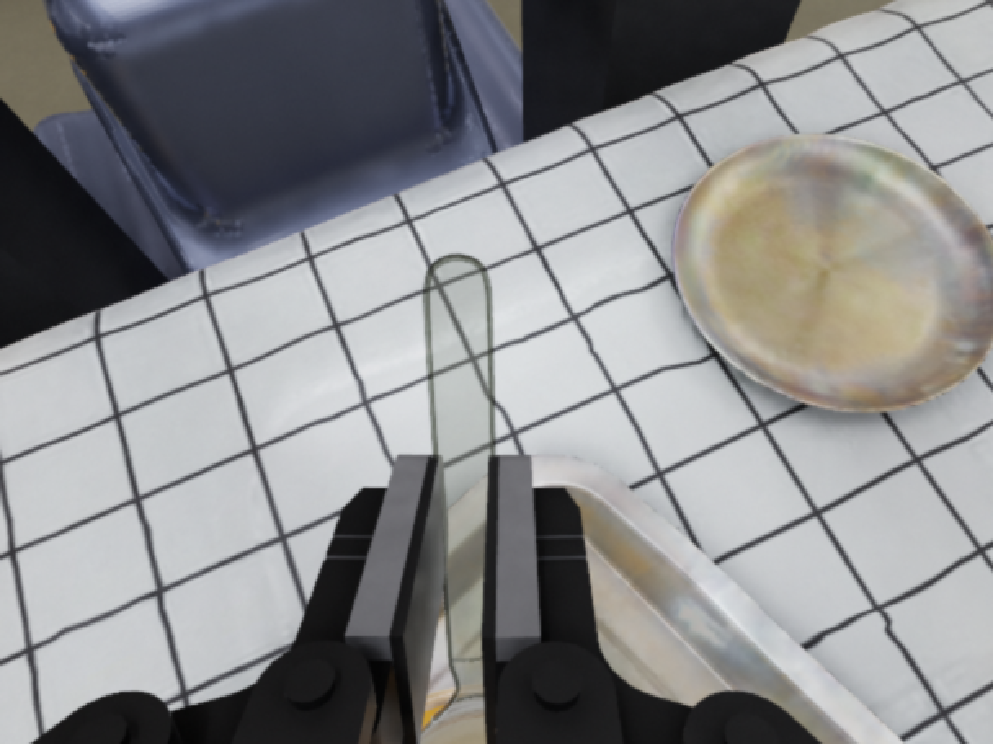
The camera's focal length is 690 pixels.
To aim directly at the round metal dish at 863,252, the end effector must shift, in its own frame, down.
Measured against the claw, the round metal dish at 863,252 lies right.
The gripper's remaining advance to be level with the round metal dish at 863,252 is 20.7cm.
